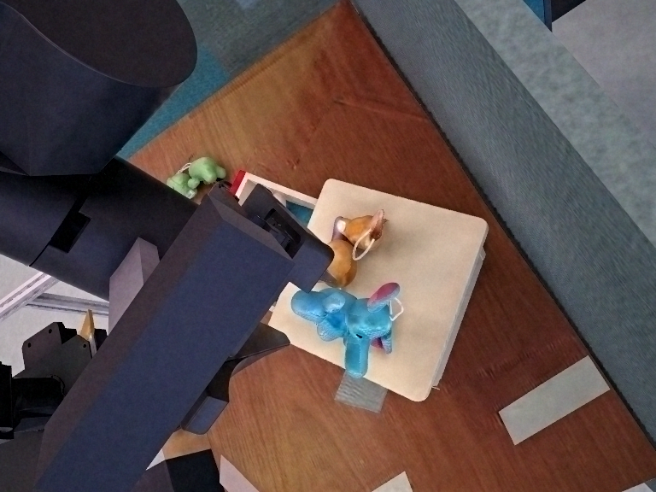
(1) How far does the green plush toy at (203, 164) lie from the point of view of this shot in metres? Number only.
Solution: 0.594
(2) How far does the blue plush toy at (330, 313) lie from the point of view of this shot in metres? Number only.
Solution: 0.341
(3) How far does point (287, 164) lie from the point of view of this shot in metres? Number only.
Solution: 0.579
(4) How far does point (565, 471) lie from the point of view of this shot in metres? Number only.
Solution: 0.398
